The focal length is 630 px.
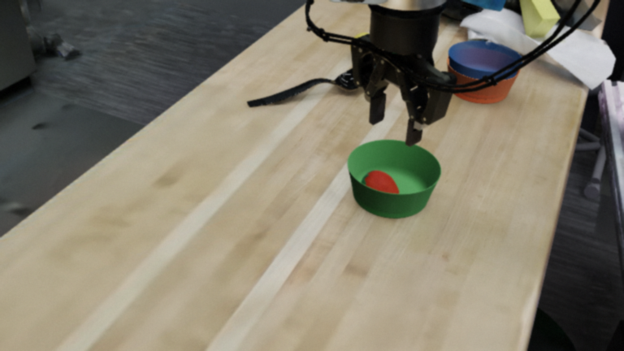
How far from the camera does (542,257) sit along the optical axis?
2.479 feet

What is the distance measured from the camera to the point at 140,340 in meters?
0.638

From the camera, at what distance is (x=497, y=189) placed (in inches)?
33.70

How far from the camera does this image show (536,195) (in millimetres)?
848

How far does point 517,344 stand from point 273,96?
55.8 cm

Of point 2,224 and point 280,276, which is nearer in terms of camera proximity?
point 280,276

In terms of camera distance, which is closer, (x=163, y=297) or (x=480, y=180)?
(x=163, y=297)

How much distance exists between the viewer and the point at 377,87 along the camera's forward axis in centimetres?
75.3

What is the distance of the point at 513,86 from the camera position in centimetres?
109.3

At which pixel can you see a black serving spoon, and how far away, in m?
(343, 80), 1.077 m

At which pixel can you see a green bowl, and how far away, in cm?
(422, 164), 84.7 cm

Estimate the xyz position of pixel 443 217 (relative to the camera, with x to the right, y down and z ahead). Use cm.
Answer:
(16.7, 5.3, 80.6)

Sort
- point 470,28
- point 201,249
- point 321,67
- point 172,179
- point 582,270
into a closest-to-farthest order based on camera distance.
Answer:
1. point 201,249
2. point 172,179
3. point 321,67
4. point 470,28
5. point 582,270

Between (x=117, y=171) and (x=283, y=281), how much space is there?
308mm

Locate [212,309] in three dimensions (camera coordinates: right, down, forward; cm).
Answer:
(-10.6, 14.3, 67.2)

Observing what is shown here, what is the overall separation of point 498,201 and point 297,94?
15.06 inches

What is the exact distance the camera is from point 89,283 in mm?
696

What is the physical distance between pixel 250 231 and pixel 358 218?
137mm

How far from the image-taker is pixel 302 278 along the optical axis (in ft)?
2.339
